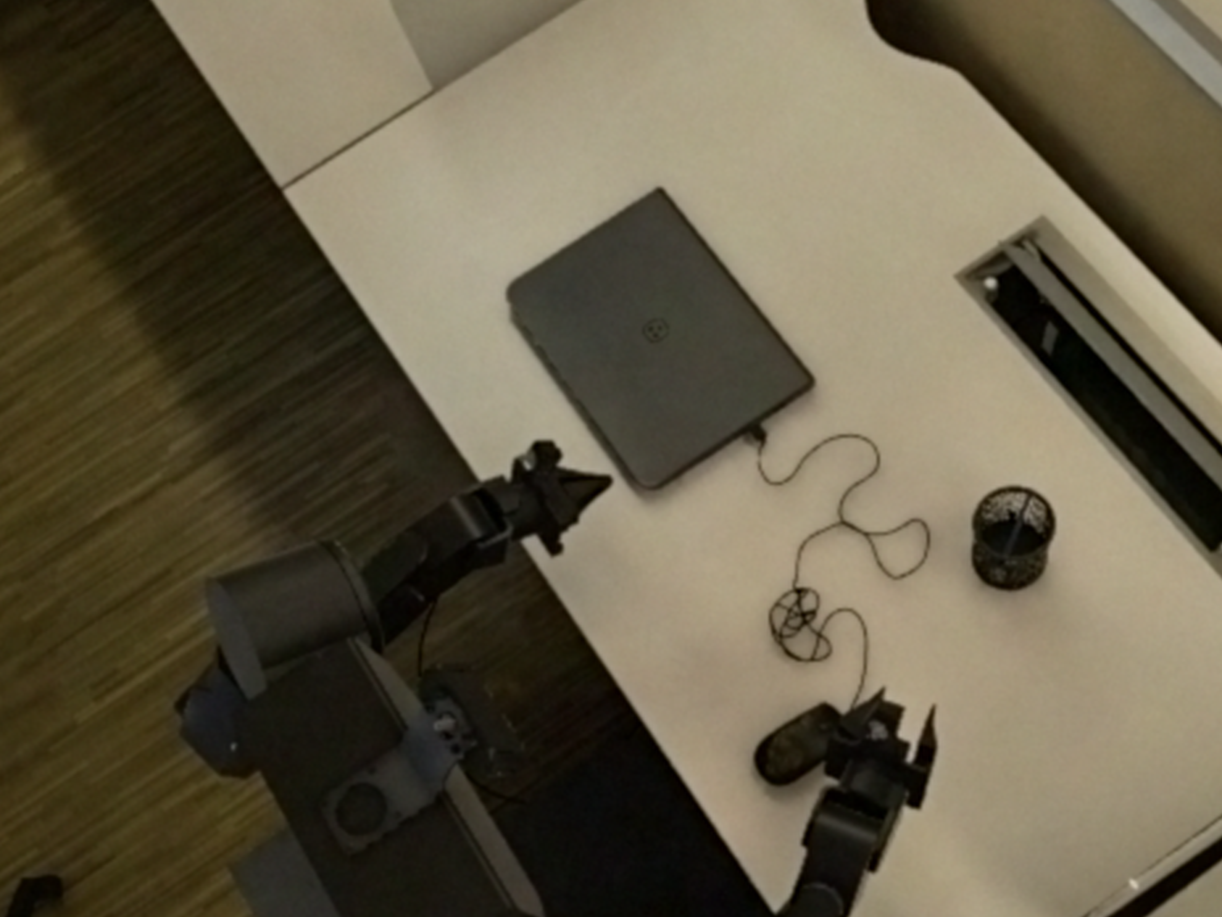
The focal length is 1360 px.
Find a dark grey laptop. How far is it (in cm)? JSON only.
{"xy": [599, 320], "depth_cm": 166.6}
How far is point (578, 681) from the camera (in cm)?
243.7
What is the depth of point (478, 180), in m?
1.778
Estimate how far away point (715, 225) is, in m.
1.714
